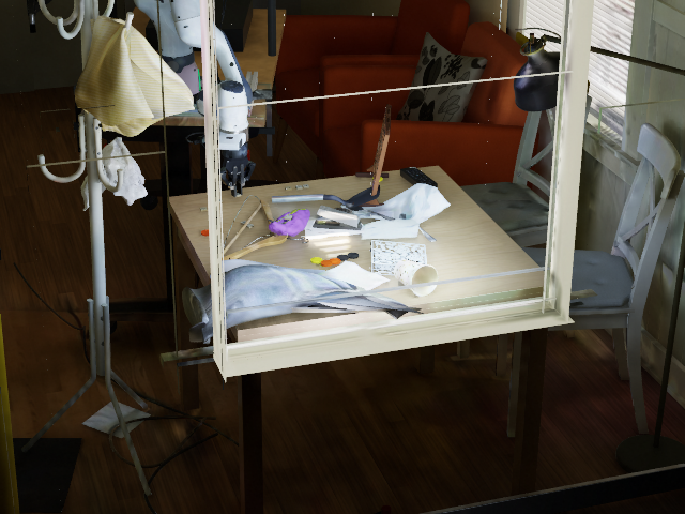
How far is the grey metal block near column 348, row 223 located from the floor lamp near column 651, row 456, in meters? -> Approximately 1.21 m
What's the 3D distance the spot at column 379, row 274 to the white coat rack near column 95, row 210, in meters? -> Approximately 0.85 m
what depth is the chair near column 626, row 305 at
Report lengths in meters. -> Approximately 4.48 m
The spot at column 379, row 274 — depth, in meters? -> Approximately 4.00 m
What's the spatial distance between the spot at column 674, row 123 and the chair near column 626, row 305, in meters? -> Approximately 0.64 m
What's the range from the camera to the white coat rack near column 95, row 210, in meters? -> Approximately 4.17 m
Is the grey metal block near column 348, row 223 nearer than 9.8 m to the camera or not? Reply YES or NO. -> YES
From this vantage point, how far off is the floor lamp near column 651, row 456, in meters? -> Approximately 4.49 m
